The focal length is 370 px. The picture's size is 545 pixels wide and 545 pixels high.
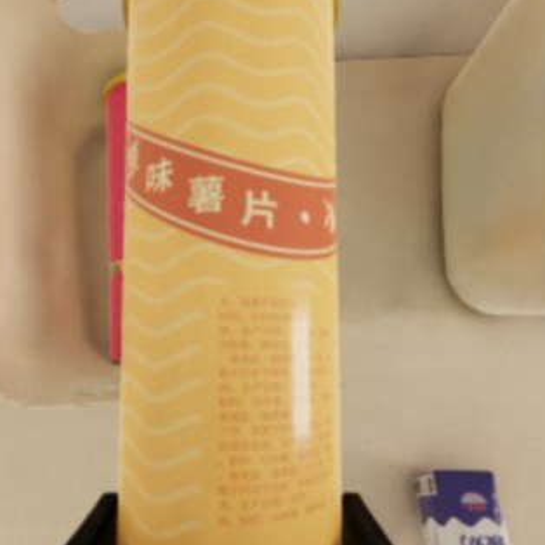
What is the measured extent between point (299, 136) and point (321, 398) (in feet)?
0.218

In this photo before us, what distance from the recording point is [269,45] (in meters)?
0.102

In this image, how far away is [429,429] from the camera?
0.320 meters

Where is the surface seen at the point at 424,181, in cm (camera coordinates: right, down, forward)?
(13.1, -7.5, 36.5)

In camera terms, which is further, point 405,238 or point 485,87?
point 405,238

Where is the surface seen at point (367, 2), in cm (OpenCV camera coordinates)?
(6.8, -20.0, 33.0)

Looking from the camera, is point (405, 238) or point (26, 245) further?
point (405, 238)

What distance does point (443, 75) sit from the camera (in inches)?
15.27

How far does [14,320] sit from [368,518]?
0.224 m

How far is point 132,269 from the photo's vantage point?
9.7 cm

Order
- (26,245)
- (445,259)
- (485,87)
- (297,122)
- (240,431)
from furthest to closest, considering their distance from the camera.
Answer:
(445,259)
(485,87)
(26,245)
(297,122)
(240,431)

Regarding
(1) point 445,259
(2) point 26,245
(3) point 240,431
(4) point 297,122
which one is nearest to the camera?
(3) point 240,431

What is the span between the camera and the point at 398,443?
12.39 inches

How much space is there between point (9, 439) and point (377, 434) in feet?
1.041

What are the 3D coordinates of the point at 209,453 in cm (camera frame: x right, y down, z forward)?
(-1.5, 4.1, 7.8)

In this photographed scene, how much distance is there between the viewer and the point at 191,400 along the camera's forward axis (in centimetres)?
8.1

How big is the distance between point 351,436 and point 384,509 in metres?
0.067

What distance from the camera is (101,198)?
0.330 m

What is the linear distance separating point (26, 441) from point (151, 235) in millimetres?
305

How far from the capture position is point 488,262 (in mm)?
283

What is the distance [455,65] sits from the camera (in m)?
0.391

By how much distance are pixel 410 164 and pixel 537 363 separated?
206 millimetres
